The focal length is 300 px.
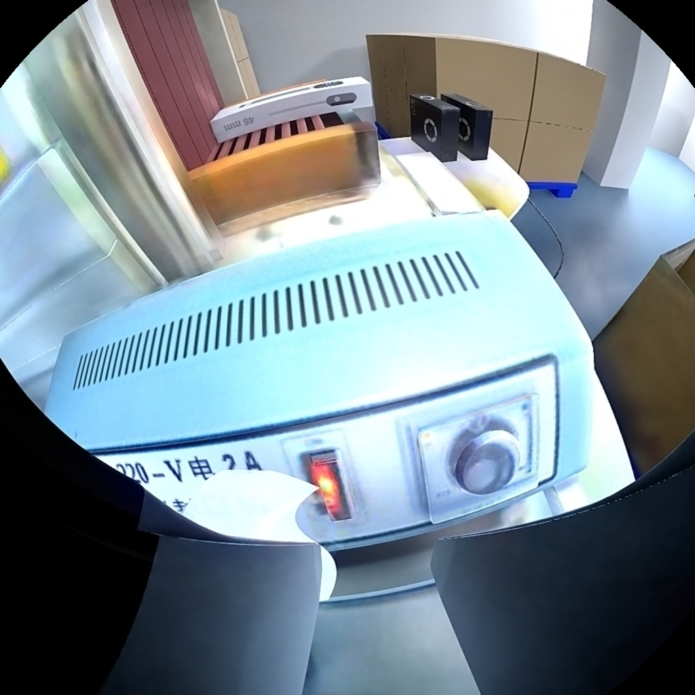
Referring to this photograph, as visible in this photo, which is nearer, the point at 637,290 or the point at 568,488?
the point at 568,488

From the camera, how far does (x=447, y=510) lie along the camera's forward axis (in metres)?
0.11

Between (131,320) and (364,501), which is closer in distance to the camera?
(364,501)

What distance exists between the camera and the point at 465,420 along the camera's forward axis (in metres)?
0.10

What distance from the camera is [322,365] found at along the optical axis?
0.388 feet

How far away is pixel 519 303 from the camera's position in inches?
4.71

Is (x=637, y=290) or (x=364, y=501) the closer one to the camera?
(x=364, y=501)

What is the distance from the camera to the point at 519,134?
1.00 m

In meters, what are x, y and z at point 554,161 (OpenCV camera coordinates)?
(1.124, -1.010, 1.119)

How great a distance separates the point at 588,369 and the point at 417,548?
0.483 feet

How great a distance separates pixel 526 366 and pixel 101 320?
9.90 inches

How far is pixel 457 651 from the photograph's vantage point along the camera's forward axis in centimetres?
6.9

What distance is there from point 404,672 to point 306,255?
0.668ft

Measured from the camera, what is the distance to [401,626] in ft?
0.28

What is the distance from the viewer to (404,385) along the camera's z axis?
0.359 ft

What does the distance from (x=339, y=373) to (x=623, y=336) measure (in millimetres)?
418

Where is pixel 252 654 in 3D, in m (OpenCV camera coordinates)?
(-0.010, 0.031, 0.018)
